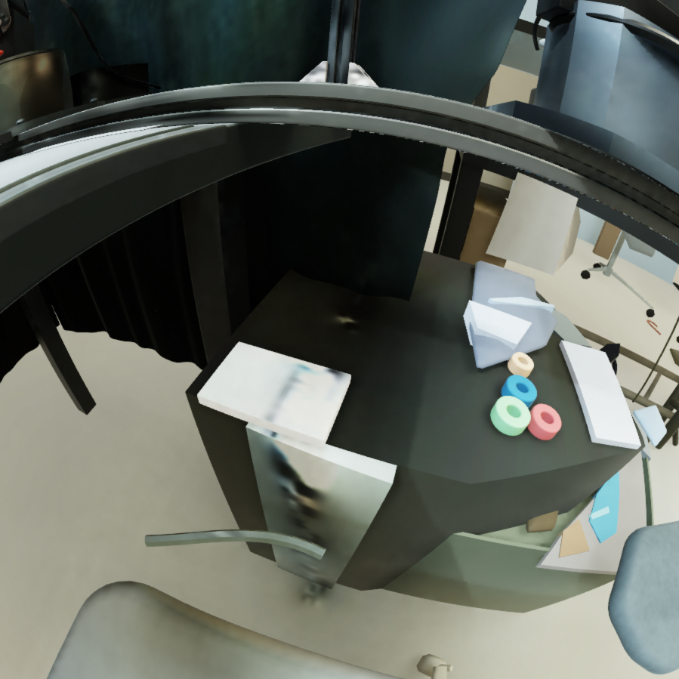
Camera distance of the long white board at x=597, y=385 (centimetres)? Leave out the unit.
33.4
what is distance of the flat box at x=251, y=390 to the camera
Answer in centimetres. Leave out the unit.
27.8
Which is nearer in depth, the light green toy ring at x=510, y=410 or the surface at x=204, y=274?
light green toy ring at x=510, y=410
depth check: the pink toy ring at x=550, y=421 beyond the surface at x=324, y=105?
yes
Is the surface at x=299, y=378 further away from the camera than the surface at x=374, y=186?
no
